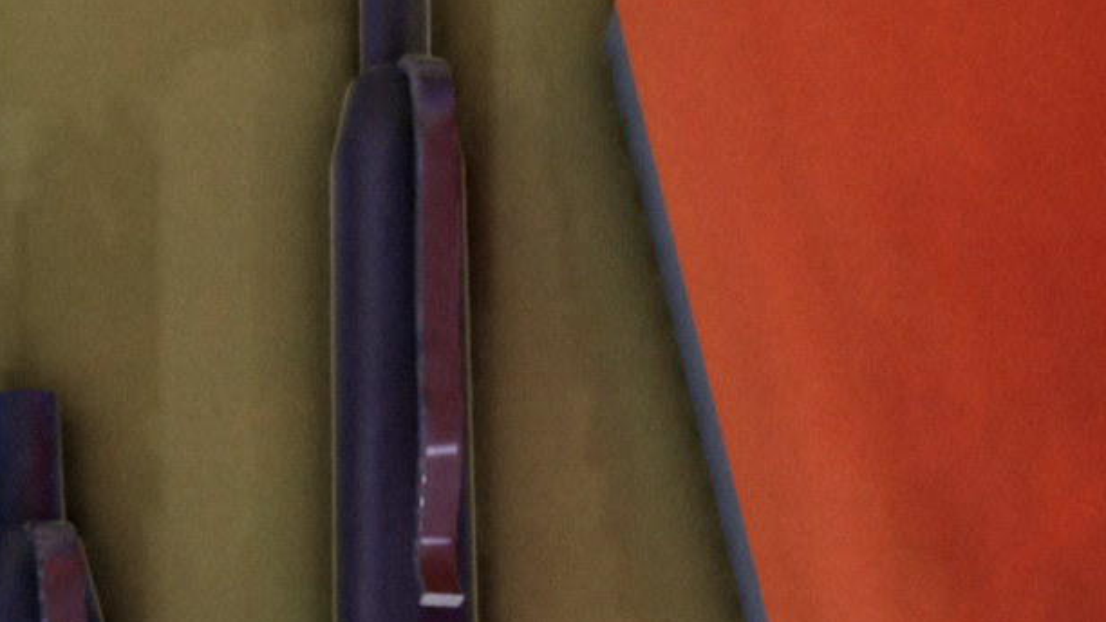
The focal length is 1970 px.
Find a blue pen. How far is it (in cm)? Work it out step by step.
Position in the image: (396, 451)
Opposite edges: (332, 547), (474, 547)
Apparent span = 474 - 332 = 142 px
Physical span ≈ 1.1 cm
Distance from the camera = focal length * physical span / apparent span = 1970 * 1.1 / 142 = 15.3 cm
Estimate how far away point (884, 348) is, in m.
0.11
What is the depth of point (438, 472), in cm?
15.4
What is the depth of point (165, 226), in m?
0.17
